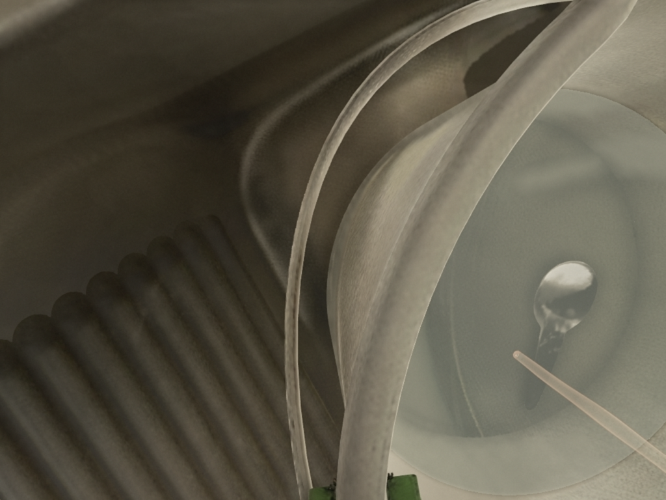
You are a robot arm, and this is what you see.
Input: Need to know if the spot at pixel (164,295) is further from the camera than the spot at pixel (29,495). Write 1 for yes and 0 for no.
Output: 1
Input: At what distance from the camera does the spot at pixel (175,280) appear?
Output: 29.1 centimeters
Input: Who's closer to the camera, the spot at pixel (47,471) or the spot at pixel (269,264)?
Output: the spot at pixel (47,471)
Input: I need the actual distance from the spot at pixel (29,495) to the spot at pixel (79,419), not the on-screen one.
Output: 3.2 centimeters
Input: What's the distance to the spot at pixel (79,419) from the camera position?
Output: 24.4 centimeters
